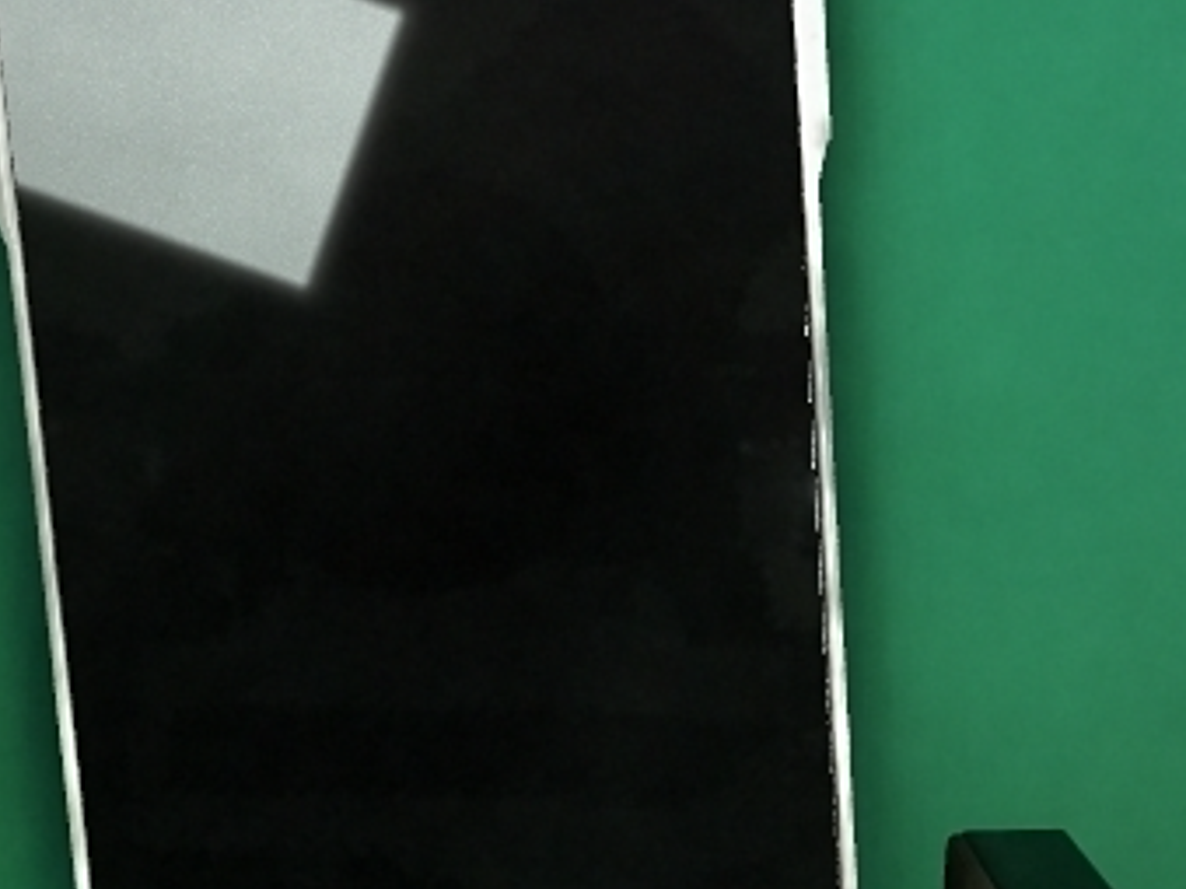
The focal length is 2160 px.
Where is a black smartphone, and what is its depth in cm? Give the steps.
Pixel: (477, 561)
Edges: (21, 370), (825, 301)
Size in pixels = sqrt((825 - 21)^2 + (370 - 301)^2) = 807 px
Actual size ≈ 7.2 cm
Depth = focal length * actual size / size in pixels = 2160 * 7.2 / 807 = 19.3 cm
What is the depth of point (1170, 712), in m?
0.21
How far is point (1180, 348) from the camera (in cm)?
20.2
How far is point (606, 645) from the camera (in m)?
0.20
